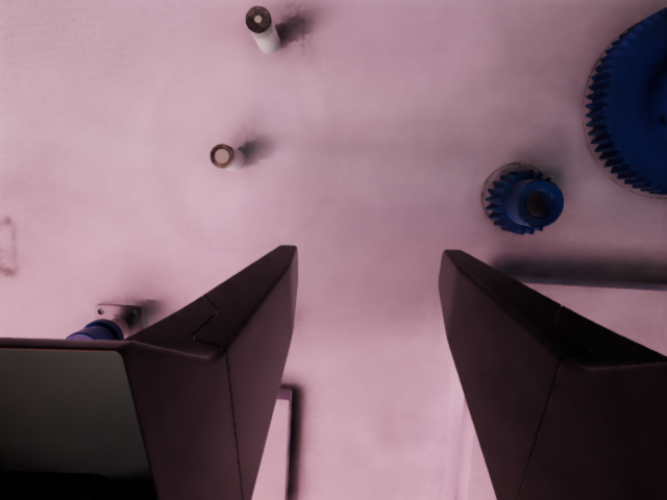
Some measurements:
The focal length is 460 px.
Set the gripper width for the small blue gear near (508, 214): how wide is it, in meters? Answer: roughly 0.026 meters
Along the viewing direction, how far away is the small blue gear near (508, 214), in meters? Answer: roughly 0.154 meters
